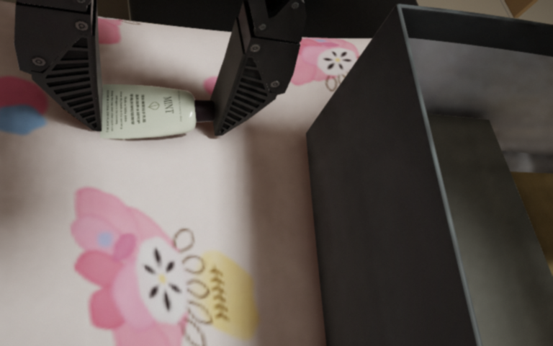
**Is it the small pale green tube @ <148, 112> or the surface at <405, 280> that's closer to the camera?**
The surface at <405, 280>.

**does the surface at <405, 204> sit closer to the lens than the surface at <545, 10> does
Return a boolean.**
True

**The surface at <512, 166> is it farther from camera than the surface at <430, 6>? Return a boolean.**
False

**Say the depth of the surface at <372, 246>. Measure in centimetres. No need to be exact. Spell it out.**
Sixteen centimetres.

